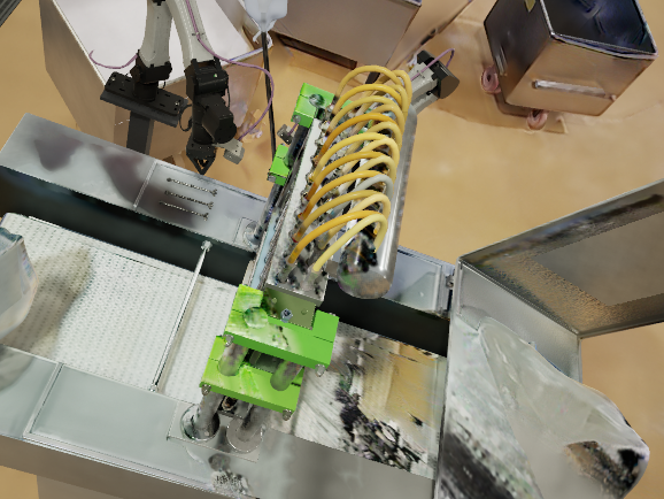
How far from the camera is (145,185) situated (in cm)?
170.4

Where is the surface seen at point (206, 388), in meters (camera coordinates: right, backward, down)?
(-0.214, -1.168, 0.236)

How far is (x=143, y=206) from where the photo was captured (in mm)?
1680

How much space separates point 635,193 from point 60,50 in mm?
2071

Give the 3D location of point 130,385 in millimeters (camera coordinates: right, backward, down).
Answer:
(-425, -1443, 287)

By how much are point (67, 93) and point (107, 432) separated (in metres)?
1.756

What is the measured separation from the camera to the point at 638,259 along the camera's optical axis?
5.542ft

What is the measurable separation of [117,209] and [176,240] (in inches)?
6.36

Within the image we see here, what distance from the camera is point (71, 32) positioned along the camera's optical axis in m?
2.341

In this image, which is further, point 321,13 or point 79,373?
point 321,13

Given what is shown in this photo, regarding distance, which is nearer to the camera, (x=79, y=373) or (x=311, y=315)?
(x=311, y=315)

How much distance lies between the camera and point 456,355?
5.485 ft

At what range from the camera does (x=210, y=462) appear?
1.409m

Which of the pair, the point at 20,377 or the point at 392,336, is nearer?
the point at 20,377

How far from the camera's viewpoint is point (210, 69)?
4.867 ft

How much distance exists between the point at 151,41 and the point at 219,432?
0.921 metres

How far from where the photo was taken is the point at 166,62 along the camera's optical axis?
5.573ft
